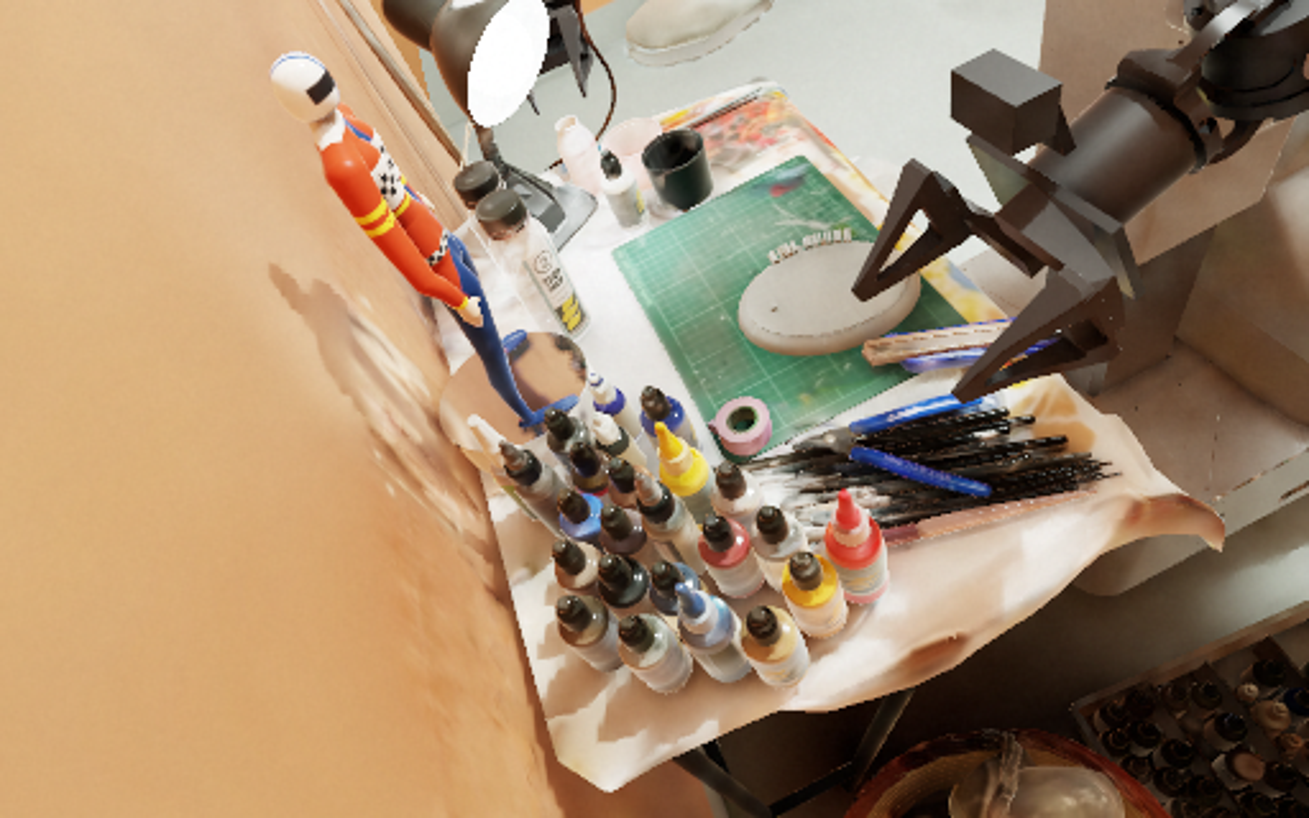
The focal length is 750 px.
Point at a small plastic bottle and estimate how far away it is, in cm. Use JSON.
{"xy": [573, 152], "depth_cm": 77.7}
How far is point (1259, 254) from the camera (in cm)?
87.3
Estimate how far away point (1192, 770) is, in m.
0.95
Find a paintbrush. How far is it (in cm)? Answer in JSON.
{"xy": [898, 520], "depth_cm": 50.7}
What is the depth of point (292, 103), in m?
0.40
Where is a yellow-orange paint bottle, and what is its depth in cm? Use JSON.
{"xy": [821, 601], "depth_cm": 44.1}
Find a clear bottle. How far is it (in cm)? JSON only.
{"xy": [545, 300], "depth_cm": 65.8}
